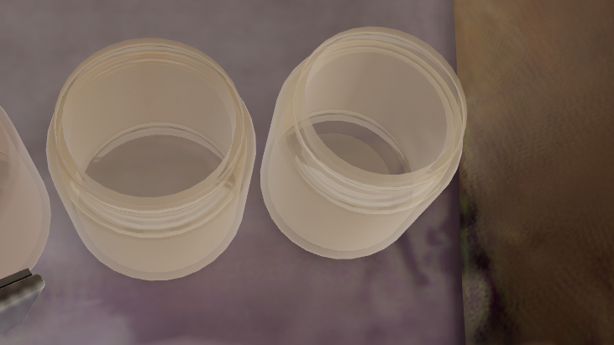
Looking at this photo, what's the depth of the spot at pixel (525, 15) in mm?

266 millimeters.

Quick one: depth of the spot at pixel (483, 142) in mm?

268 millimeters.

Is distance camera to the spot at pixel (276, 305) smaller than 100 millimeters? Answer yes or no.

No.

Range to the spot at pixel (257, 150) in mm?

275 millimeters.

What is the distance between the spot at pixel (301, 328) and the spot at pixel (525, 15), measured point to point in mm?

140 millimeters.

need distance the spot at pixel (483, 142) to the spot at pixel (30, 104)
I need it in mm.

168 millimeters.

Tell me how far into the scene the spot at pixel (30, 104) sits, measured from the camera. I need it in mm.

269 millimeters.

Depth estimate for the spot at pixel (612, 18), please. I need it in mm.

240 millimeters.

